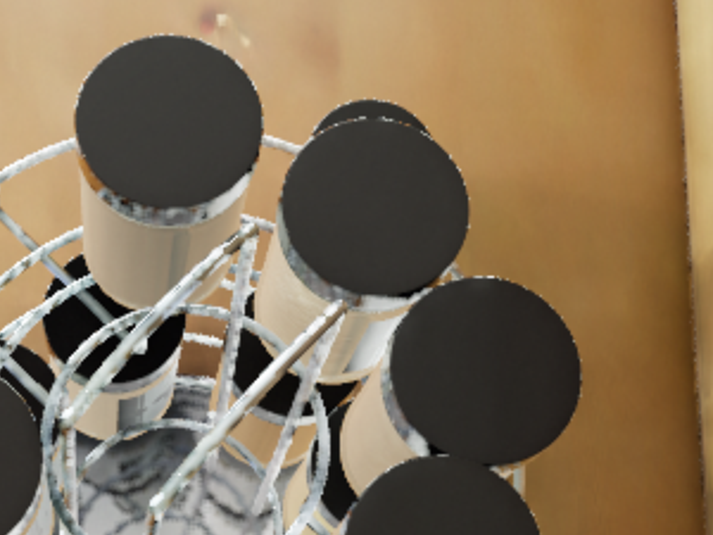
The camera depth at the spice rack @ <174, 479> is 32.2 cm.
The camera's distance to the spot at <554, 122> comes out to 64.6 cm.
The depth gap between the spot at <150, 143> and the farther spot at <96, 510> is 19.8 cm.
The spot at <554, 122> lies at a distance from the spice rack @ <174, 479> of about 35.9 cm.
The camera is separated from the spot at <621, 334> by 62.2 cm.
The depth of the spot at <652, 510> is 60.1 cm.
In this image, the depth of the spot at <697, 124> is roughly 63.6 cm.
